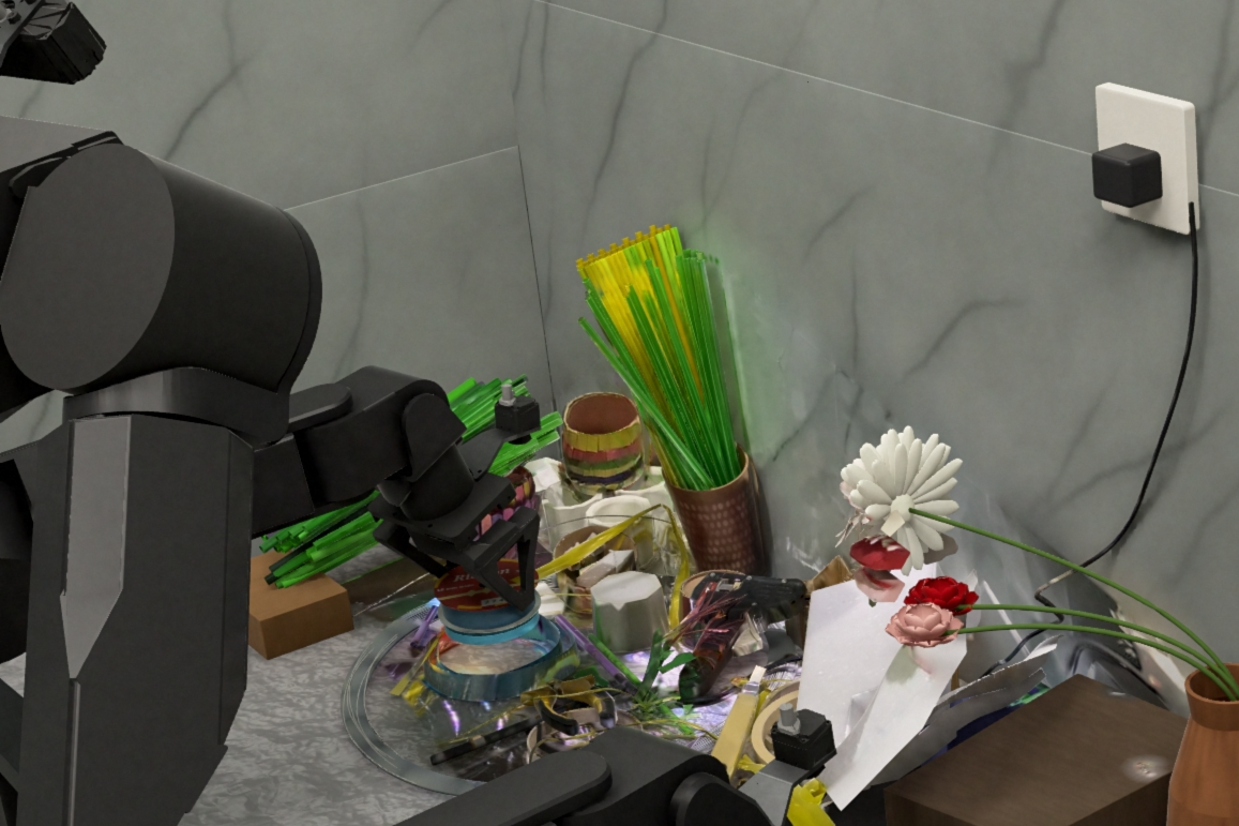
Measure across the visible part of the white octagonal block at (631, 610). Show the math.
True size ≈ 5.8 cm
Edges: (592, 618), (664, 604)
Size in the image = √((664 − 592)² + (618 − 604)²) = 73 px
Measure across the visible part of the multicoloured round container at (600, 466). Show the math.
True size ≈ 9.0 cm
Edges: (600, 392), (606, 495)
Size in the image = √((606 − 600)² + (495 − 392)²) = 103 px
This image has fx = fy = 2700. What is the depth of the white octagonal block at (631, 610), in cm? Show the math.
Distance from the camera = focal length × true size / size in the image = 2700 × 5.8 / 73 = 214.5 cm
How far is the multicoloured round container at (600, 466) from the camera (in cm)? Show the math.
Distance from the camera = focal length × true size / size in the image = 2700 × 9.0 / 103 = 235.9 cm
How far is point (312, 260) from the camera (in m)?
1.320
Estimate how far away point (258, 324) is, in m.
1.284
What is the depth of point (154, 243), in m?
1.247
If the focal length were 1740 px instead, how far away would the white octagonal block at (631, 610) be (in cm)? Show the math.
Distance from the camera = focal length × true size / size in the image = 1740 × 5.8 / 73 = 138.2 cm
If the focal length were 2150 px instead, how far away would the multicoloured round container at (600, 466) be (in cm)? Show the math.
Distance from the camera = focal length × true size / size in the image = 2150 × 9.0 / 103 = 187.9 cm
